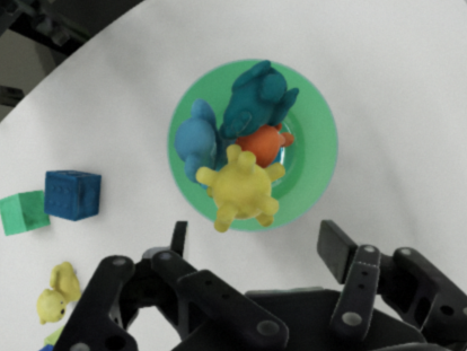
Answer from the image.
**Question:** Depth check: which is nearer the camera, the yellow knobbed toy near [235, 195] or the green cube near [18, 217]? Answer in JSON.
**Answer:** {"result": "yellow knobbed toy"}

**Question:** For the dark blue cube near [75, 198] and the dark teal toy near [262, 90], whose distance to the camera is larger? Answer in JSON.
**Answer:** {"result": "dark blue cube"}

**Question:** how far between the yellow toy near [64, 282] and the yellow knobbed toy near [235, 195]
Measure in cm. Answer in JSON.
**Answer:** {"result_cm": 29.5}

